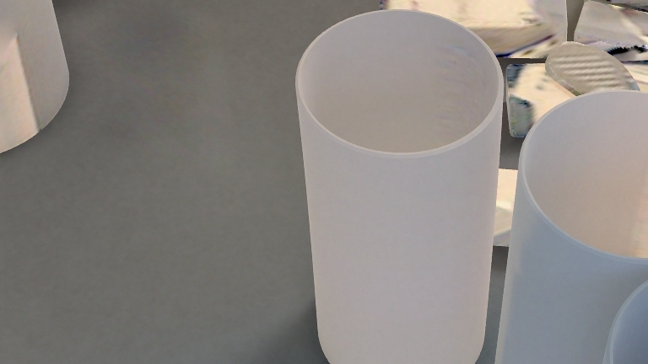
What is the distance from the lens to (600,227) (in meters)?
0.596

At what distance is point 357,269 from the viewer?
0.573 m

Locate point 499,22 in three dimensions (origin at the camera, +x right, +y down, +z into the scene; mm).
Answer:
(97, -89, 762)

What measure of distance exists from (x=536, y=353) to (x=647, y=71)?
0.796ft

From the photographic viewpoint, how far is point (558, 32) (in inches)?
30.10

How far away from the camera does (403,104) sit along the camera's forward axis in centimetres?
60.4

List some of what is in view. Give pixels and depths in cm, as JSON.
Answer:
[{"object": "white tube", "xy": [363, 136], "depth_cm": 61.5}]

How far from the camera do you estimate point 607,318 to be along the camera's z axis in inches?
19.94

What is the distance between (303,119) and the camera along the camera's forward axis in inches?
21.02

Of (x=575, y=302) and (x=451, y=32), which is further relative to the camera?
(x=451, y=32)

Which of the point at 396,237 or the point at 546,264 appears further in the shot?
the point at 396,237

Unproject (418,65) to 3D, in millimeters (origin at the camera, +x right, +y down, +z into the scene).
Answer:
(40, -50, 585)

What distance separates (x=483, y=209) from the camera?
1.841ft

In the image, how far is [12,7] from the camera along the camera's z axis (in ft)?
2.255

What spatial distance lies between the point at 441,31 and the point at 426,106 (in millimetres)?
47

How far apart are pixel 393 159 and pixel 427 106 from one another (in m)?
0.095

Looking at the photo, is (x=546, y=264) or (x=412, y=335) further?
(x=412, y=335)

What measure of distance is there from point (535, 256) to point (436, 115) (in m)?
0.113
